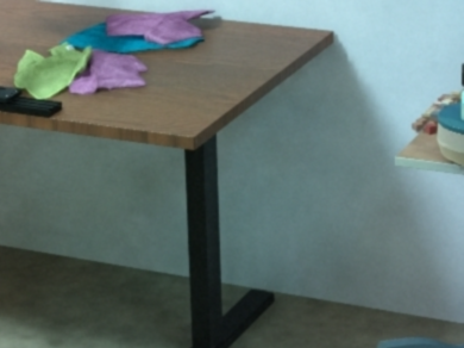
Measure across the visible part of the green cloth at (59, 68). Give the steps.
Physical size ≈ 17.1 cm
Endpoints: (14, 79), (86, 63)
Apparent size = √((86 − 14)² + (79 − 63)²) = 74 px
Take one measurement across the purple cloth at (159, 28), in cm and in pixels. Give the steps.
Physical size ≈ 22.5 cm
Endpoints: (105, 31), (196, 26)
Apparent size = √((196 − 105)² + (31 − 26)²) = 91 px
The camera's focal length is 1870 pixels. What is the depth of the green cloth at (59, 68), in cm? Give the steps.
Depth = focal length × physical size / apparent size = 1870 × 17.1 / 74 = 432.1 cm
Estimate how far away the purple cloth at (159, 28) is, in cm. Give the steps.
Depth = focal length × physical size / apparent size = 1870 × 22.5 / 91 = 462.4 cm
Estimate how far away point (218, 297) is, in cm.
460.8
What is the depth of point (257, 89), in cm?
424.5
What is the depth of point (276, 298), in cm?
494.9
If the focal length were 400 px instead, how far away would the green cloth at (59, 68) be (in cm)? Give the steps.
Depth = focal length × physical size / apparent size = 400 × 17.1 / 74 = 92.4 cm
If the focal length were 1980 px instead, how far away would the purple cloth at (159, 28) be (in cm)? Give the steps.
Depth = focal length × physical size / apparent size = 1980 × 22.5 / 91 = 489.6 cm
